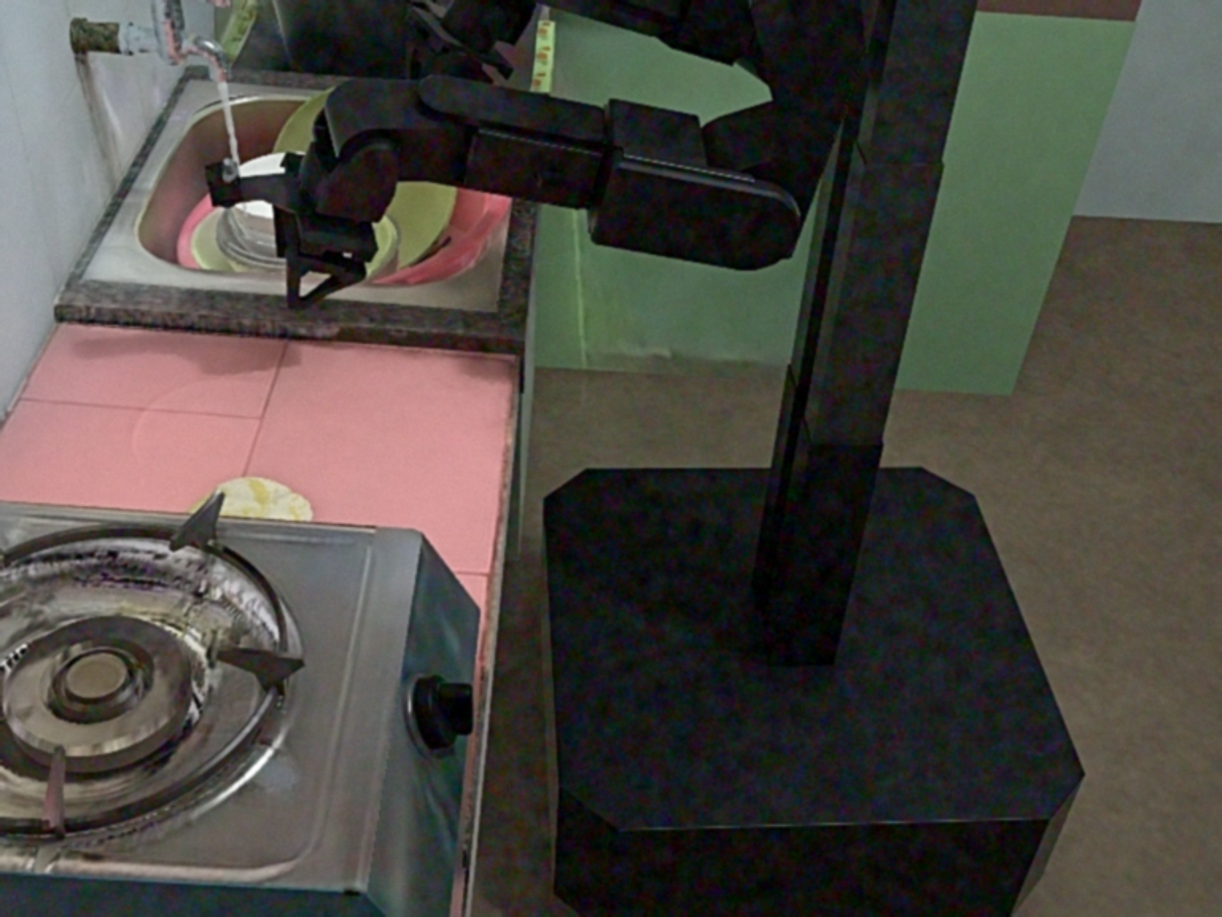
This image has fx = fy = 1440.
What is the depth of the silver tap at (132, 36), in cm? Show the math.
True size ≈ 13.6 cm
Endpoints: (70, 24), (225, 54)
Size in pixels = √((225 - 70)² + (54 - 24)²) = 158 px
Depth = focal length · true size / size in pixels = 1440 · 13.6 / 158 = 123.9 cm
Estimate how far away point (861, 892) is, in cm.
167.1
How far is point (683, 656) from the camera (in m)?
1.760
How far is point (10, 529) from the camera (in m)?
0.945
